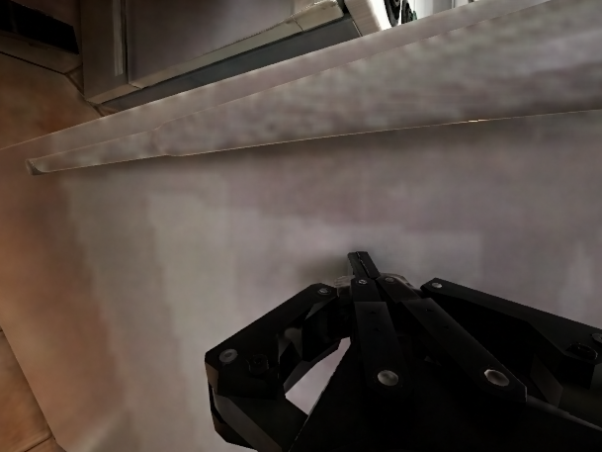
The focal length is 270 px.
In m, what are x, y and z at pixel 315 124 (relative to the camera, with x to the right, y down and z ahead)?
(0.006, -0.044, 0.117)

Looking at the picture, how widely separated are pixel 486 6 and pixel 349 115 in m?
0.071

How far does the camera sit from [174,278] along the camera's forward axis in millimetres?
269

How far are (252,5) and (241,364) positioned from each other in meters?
0.624

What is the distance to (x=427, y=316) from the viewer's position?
8.8 cm

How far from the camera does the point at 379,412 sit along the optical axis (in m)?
0.064

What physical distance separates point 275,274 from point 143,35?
2.534ft

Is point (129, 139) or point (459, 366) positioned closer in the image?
point (459, 366)

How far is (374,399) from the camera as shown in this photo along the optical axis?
63 millimetres

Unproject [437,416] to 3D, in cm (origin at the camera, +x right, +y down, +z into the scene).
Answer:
(3.1, 4.4, 6.3)

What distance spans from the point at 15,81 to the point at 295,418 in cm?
105.4

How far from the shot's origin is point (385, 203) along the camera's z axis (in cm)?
15.1

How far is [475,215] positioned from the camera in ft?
0.434

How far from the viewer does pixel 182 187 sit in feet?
0.737

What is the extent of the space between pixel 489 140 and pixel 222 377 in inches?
5.52

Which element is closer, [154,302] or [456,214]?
[456,214]

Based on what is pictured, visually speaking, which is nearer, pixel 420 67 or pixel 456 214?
pixel 420 67

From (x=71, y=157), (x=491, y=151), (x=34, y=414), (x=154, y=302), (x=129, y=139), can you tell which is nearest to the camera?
(x=491, y=151)

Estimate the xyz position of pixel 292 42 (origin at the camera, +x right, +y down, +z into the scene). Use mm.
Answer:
(-18, -359, 526)

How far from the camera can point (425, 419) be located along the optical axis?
0.062 m

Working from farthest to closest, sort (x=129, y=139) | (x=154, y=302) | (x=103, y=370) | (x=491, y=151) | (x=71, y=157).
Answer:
(x=103, y=370) > (x=154, y=302) > (x=71, y=157) > (x=129, y=139) > (x=491, y=151)

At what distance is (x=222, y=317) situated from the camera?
251mm

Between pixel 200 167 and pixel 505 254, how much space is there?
0.660 ft
